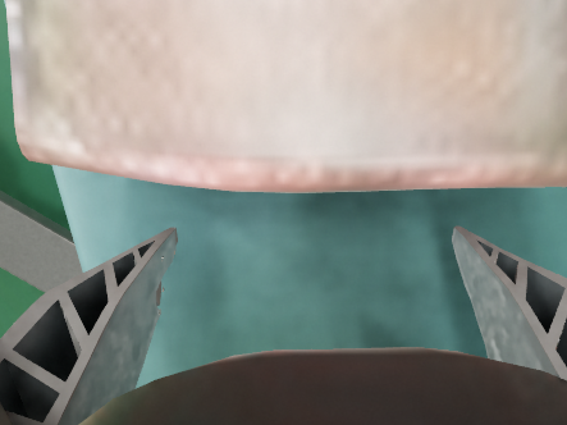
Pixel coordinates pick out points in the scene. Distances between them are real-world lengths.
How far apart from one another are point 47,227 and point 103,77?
768 millimetres

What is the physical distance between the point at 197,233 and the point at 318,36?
105mm

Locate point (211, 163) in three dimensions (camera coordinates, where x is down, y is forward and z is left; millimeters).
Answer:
(-11, 126, 16)

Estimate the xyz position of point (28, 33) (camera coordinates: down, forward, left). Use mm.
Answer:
(-38, 124, 54)

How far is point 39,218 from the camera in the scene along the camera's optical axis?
2.753 ft

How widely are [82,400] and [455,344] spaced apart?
0.484 feet

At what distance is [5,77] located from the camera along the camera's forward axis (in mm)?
938

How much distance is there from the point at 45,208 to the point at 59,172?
2.703ft

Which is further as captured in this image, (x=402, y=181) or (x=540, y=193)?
(x=540, y=193)

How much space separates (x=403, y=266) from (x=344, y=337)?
34mm

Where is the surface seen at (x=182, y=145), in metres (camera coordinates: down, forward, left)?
(-0.015, 0.125, 0.022)

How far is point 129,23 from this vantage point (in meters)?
0.12

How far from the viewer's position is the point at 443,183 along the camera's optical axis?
0.421ft

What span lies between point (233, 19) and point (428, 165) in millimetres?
52

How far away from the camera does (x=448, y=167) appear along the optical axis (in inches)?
4.89

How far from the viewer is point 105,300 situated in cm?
13.0

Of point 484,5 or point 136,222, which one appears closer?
point 484,5

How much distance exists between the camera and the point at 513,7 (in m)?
0.12

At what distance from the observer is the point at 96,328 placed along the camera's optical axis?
0.11m

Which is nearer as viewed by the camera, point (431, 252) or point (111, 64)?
point (111, 64)

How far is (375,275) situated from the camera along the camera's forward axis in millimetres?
205
